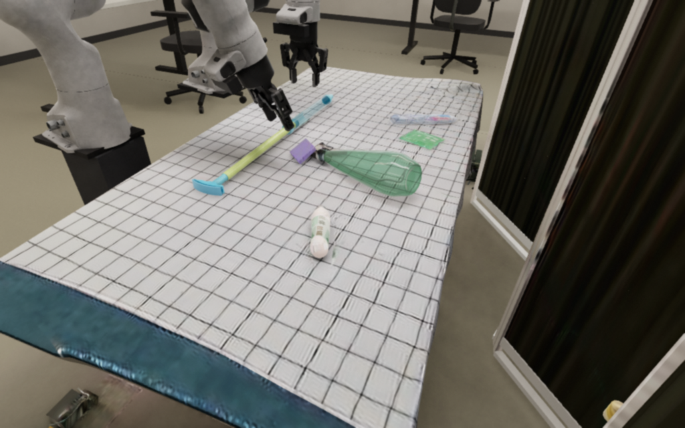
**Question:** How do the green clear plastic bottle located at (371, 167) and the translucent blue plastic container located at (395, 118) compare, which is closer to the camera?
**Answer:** the green clear plastic bottle

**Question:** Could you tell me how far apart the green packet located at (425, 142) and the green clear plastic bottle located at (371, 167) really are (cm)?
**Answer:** ~32.1 centimetres

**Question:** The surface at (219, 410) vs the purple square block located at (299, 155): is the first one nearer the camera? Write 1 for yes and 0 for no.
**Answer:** 1

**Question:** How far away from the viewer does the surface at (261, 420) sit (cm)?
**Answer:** ~45.5 centimetres

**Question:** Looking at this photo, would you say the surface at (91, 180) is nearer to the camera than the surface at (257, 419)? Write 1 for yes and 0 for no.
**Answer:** 0

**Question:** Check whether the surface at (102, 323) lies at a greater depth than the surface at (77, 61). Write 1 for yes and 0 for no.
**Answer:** 0

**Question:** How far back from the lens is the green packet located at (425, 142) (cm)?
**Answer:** ~106.7 centimetres

